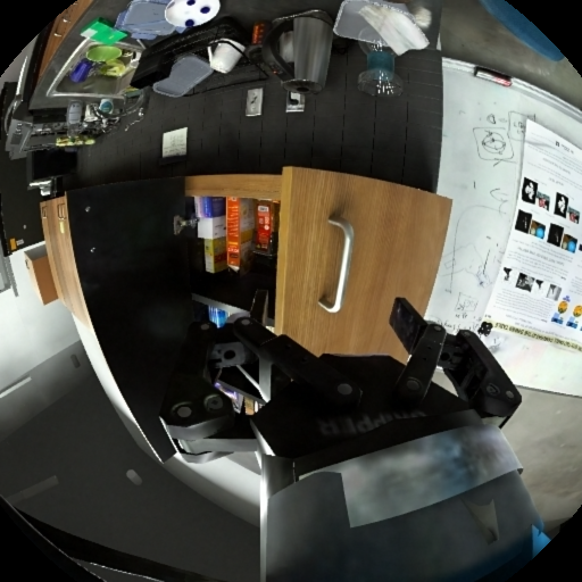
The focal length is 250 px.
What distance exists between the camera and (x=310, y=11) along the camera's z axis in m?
0.344

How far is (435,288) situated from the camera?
833 mm

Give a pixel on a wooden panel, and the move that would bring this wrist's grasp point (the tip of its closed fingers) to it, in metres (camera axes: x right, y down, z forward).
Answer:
[60, 201], offset (-1.609, -0.617, 0.934)

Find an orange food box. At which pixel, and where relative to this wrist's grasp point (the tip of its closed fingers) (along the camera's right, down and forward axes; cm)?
[234,226], offset (-19.5, -19.5, 53.8)

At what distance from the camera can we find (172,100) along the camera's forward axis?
0.834 m

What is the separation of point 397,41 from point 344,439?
2.455 ft

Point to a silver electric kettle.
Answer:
[298,55]

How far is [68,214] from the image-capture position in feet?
1.215

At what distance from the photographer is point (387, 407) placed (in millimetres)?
74

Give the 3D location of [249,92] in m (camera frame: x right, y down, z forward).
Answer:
(-0.152, -0.725, 0.698)

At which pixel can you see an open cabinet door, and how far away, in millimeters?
(150,223), 568 millimeters

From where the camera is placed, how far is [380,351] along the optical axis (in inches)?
16.77

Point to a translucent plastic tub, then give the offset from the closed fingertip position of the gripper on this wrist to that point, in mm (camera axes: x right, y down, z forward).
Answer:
(364, 32), offset (160, -666, 194)

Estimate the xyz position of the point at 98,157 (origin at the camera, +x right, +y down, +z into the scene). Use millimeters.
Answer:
(-1373, -952, 1214)

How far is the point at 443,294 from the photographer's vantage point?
0.827 m

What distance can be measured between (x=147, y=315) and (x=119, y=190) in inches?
13.99

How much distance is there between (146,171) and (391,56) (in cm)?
121.1

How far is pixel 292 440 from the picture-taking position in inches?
2.46

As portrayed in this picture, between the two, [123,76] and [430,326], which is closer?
[430,326]

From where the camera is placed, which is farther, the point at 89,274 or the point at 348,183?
the point at 89,274

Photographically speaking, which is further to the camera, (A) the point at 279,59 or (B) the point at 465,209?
(B) the point at 465,209

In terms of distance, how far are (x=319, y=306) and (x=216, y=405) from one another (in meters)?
0.235
